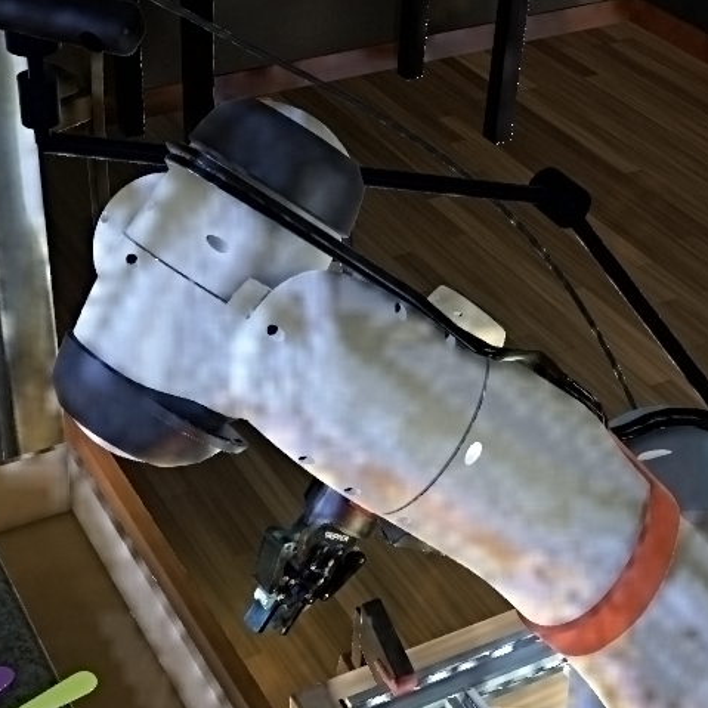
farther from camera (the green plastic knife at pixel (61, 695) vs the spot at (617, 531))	The green plastic knife at pixel (61, 695)
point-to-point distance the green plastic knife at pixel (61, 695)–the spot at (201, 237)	46.9 centimetres
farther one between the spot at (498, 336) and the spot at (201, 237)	The spot at (498, 336)
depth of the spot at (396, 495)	69.2 centimetres
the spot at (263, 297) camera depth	70.4 centimetres
